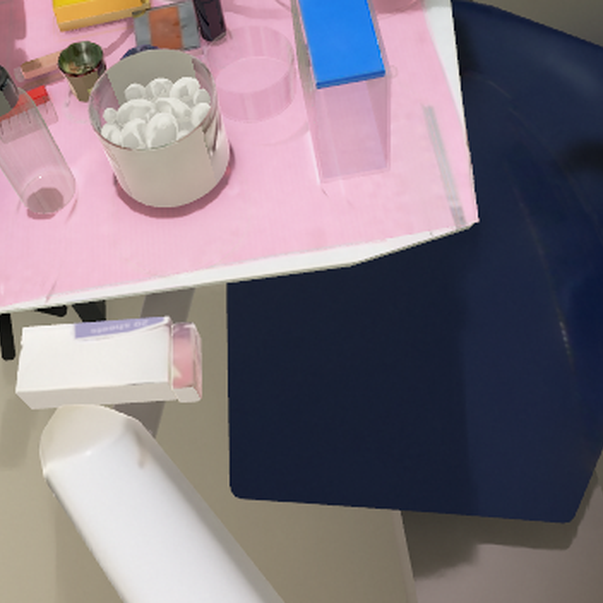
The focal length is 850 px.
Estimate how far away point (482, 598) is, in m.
1.01
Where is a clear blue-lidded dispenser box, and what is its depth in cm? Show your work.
Position in the image: (345, 43)
Edge pixels: (303, 92), (395, 76)
Apparent span = √((395 - 303)² + (92 - 76)²) = 93 px
Physical span ≈ 4.9 cm
Depth = focal length × physical span / apparent span = 850 × 4.9 / 93 = 44.8 cm
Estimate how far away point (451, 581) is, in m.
1.02
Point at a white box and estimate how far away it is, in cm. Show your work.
Position in the image: (167, 370)
Edge pixels: (18, 366), (202, 358)
Apparent span = √((202 - 18)² + (366 - 358)²) = 184 px
Physical span ≈ 10.7 cm
Depth = focal length × physical span / apparent span = 850 × 10.7 / 184 = 49.4 cm
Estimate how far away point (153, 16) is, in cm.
58.9
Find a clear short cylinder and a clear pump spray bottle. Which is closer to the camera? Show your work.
Clear short cylinder: at (238, 71), depth ≈ 56.2 cm
Clear pump spray bottle: at (5, 134), depth ≈ 46.0 cm
Depths: 46.0 < 56.2
Closer: clear pump spray bottle
